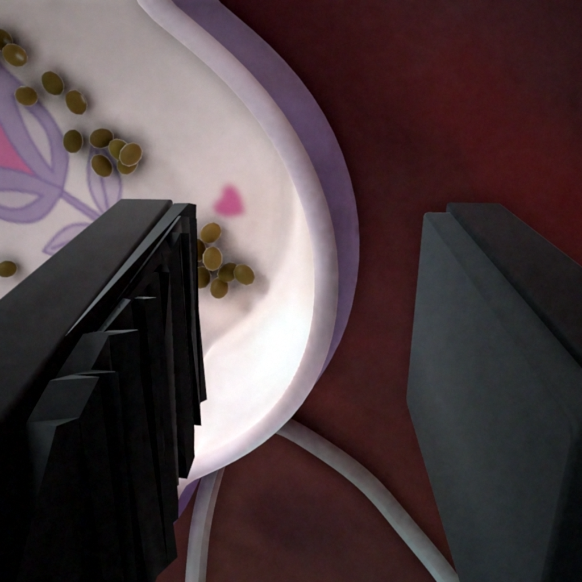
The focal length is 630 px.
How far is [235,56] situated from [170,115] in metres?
0.046

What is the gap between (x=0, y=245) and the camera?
0.142 m

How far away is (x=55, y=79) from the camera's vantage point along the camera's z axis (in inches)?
4.77

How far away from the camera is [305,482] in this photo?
150 mm

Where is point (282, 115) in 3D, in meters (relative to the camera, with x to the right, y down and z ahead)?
(-0.001, -0.022, 0.078)

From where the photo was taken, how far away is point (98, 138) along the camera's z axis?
0.122 metres

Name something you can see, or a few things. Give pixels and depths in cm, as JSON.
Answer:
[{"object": "mung bean", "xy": [71, 144], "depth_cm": 12.4}, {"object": "white charging cable", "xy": [392, 510], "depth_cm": 13.1}]

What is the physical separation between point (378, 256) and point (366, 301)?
10 mm

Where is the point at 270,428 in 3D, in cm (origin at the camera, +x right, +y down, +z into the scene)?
(-0.3, 2.1, 9.5)

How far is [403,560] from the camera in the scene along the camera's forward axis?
0.151 meters

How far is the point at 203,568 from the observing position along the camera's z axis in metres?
0.132

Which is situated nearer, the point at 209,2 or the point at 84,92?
the point at 209,2

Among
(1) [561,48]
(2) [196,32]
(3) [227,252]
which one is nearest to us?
(2) [196,32]

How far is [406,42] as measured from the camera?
0.109m

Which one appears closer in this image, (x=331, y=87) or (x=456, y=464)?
(x=456, y=464)

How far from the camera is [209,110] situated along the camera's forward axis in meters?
0.119
